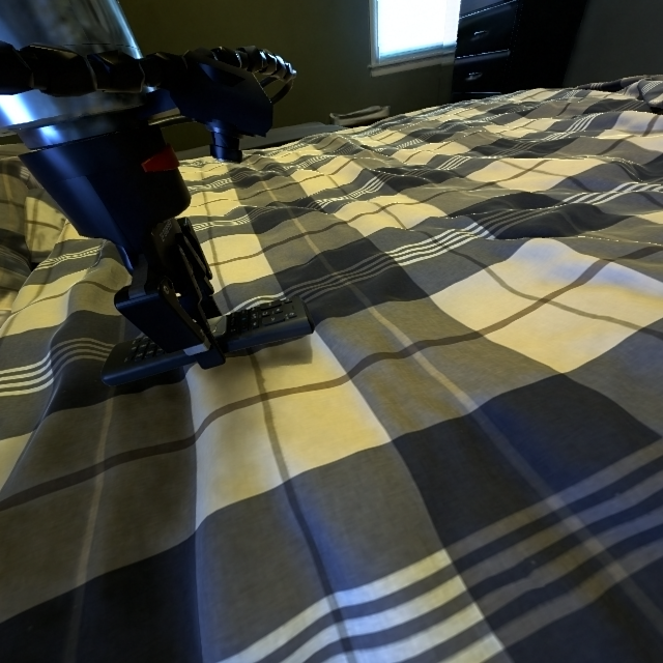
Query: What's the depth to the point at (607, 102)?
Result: 0.747 m
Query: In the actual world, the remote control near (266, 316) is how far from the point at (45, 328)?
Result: 0.310 m
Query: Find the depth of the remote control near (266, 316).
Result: 0.270 m
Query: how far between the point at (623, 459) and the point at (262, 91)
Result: 0.267 m
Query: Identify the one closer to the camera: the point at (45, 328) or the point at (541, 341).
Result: The point at (541, 341)
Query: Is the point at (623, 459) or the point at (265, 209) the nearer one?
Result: The point at (623, 459)
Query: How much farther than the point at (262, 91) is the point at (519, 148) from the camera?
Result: 0.545 m
